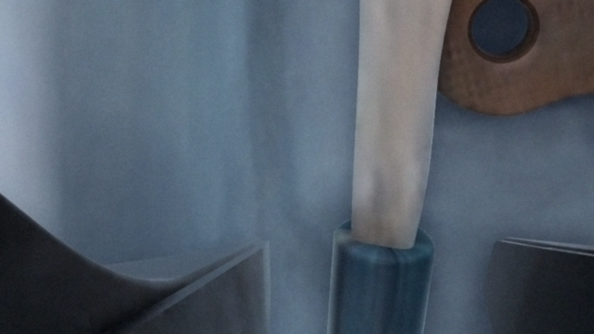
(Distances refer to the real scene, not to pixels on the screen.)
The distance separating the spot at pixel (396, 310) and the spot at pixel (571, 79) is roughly 4 cm.
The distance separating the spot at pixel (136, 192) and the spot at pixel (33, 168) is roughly 2 cm.
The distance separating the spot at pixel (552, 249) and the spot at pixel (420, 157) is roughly 2 cm.
